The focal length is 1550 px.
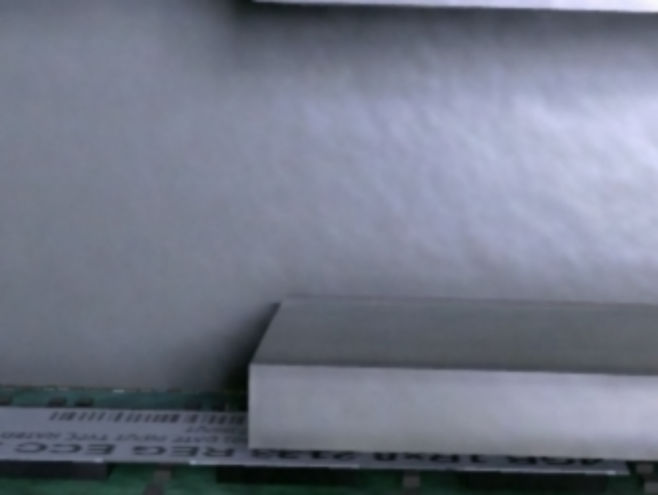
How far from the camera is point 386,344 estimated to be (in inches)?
3.75

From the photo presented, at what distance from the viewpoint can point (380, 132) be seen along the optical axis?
0.110m

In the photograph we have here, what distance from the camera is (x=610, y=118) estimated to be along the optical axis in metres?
0.108

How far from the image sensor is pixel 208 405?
0.110m

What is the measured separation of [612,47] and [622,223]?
0.041ft

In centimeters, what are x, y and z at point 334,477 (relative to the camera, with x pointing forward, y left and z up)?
(9.3, 0.0, -1.4)

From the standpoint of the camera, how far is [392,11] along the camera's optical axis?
108 mm

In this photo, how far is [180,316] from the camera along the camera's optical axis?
0.113 metres

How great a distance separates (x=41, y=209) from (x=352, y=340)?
2.8 cm

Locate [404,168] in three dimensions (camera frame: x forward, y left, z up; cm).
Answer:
(11.0, -0.5, 0.6)

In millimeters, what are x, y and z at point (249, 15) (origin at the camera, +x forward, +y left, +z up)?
(109, 6, 16)

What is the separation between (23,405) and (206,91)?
25 millimetres

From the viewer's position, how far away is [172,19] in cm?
10.9

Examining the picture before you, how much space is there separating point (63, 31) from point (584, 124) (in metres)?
0.037

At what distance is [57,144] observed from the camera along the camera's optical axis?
0.111m

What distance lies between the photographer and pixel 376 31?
109mm

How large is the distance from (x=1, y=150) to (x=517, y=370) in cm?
4.3

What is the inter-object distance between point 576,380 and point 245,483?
21 mm
